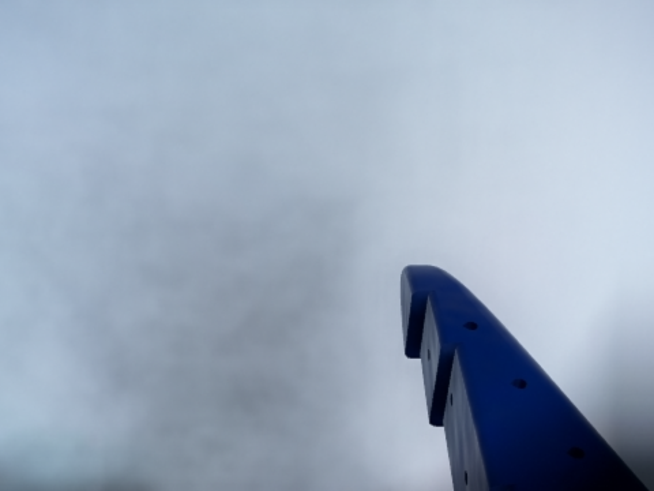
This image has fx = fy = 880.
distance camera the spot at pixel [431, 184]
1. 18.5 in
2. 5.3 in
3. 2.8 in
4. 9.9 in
2. 5.3 in
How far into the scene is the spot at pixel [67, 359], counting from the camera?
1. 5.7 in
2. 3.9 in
1. 5.7 in
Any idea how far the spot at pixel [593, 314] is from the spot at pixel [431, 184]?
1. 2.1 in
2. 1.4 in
2. 1.4 in
